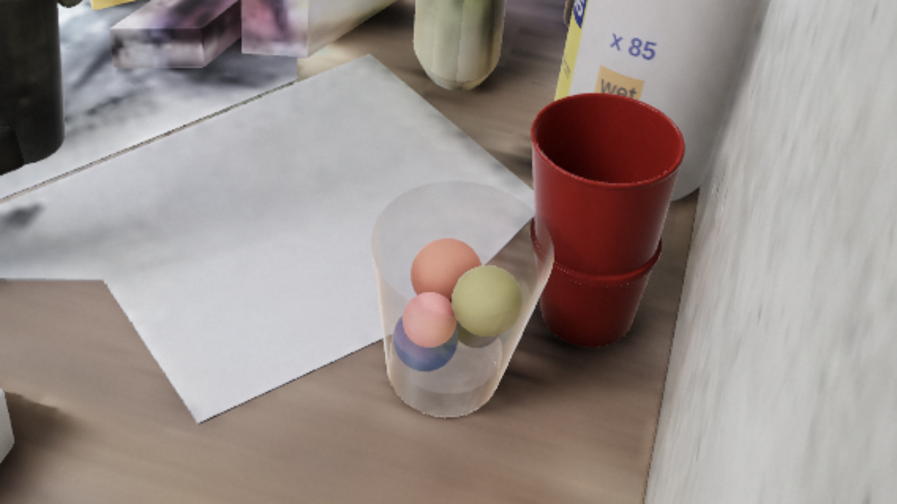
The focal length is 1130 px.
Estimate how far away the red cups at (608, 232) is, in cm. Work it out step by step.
Physical size ≈ 14.5 cm
Endpoints: (608, 93), (608, 344)
Apparent size = 344 - 93 = 251 px
Depth = focal length * physical size / apparent size = 1130 * 14.5 / 251 = 65.3 cm
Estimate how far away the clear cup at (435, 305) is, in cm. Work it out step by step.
Physical size ≈ 12.3 cm
Endpoints: (395, 391), (492, 186)
Apparent size = sqrt((492 - 395)^2 + (391 - 186)^2) = 227 px
Depth = focal length * physical size / apparent size = 1130 * 12.3 / 227 = 61.2 cm
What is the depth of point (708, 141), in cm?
73.2
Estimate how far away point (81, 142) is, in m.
0.783
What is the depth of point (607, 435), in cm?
61.1
